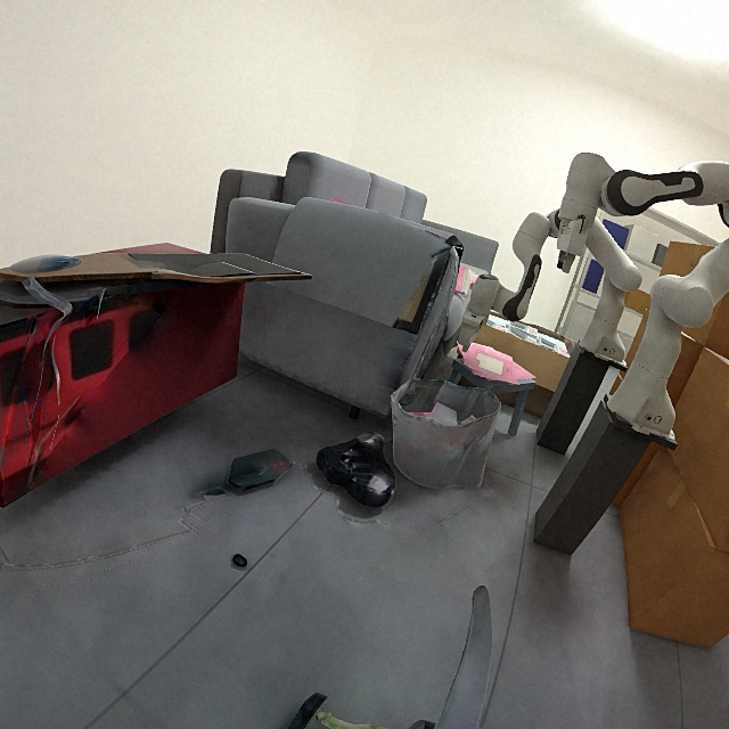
What's the range from the camera to the glossy black bag near column 366, row 467?
A. 221.6cm B. 107.6cm
B
How far apart are the flat dark green slab near column 248, row 466 and the glossy black bag near column 366, row 467 in real space, point to point?
A. 72.3cm B. 153.8cm C. 34.0cm D. 327.0cm
C
What's the 3D distance the grey sofa near column 404, row 276 to the dark grey sheet near column 185, row 265?
A. 57.8cm B. 116.8cm
A
how far is it the cardboard carton near column 666, row 566 to the translucent grey container near column 460, row 437
A. 133.8cm B. 73.1cm
B
Which one is closer up, the grey sofa near column 404, row 276 or the dark grey sheet near column 185, row 265?
A. the dark grey sheet B. the grey sofa
A
